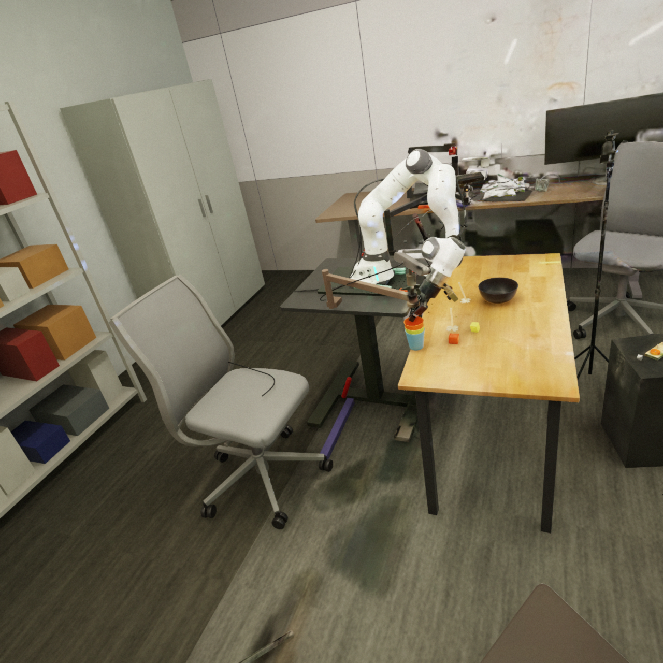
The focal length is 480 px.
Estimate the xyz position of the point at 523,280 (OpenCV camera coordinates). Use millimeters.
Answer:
(918, -243, 2312)

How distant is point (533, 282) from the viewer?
2.277 m

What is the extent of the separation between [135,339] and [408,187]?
53.03 inches

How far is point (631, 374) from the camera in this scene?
2036mm

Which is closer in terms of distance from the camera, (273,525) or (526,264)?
(273,525)

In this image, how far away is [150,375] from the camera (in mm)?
2042

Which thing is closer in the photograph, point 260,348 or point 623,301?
point 623,301

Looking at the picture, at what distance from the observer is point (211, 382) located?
243.9 cm

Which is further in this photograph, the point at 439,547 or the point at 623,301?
the point at 623,301

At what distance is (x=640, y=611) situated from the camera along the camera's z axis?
1.669m

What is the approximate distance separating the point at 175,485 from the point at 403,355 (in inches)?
64.42

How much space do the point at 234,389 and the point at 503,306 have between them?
1286mm

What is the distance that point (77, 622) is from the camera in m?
1.991

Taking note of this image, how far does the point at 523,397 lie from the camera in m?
1.623

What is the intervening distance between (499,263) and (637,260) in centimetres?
88.9

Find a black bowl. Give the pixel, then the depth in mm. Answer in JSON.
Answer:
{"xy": [508, 287], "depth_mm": 2220}

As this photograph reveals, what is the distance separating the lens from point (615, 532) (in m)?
1.935

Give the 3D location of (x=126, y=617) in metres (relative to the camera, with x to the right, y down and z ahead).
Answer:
(-0.833, 1.164, 1.972)
